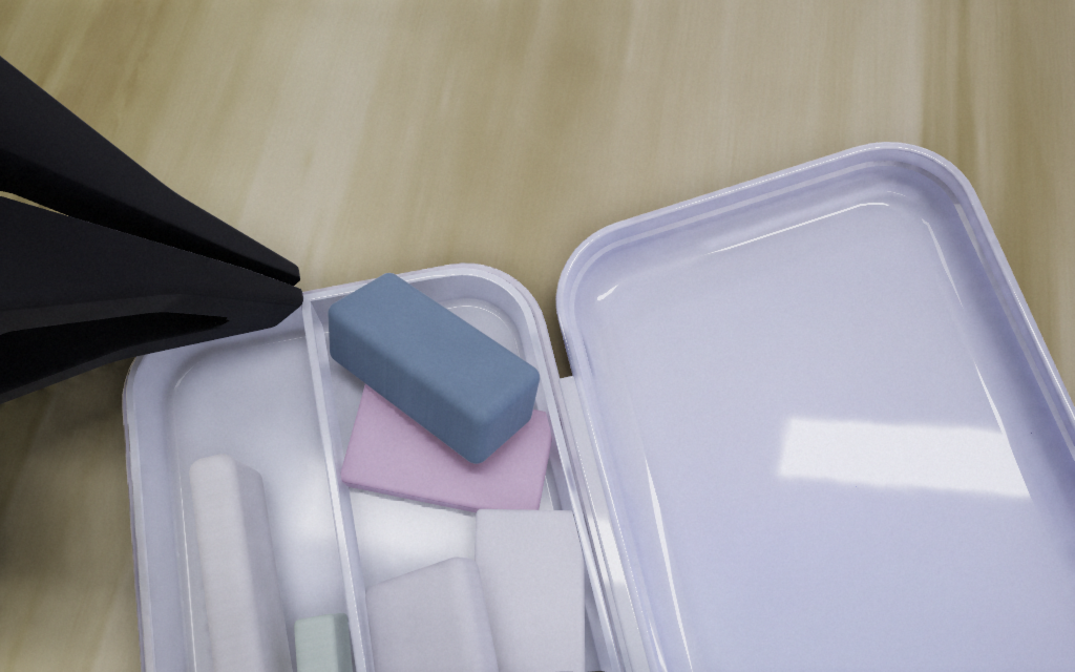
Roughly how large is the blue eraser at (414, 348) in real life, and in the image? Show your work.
Real size ≈ 4.6 cm
Endpoints: (344, 296), (520, 428)
Size in the image = sqrt((520 - 344)^2 + (428 - 296)^2) = 220 px
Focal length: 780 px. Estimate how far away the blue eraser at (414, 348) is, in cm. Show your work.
Distance from the camera = focal length * real size / size in the image = 780 * 4.6 / 220 = 16.3 cm
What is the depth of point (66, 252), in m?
0.116
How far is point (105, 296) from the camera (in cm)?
12.1
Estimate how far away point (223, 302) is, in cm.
14.8
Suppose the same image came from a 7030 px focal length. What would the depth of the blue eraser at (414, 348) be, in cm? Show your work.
Distance from the camera = focal length * real size / size in the image = 7030 * 4.6 / 220 = 147.0 cm
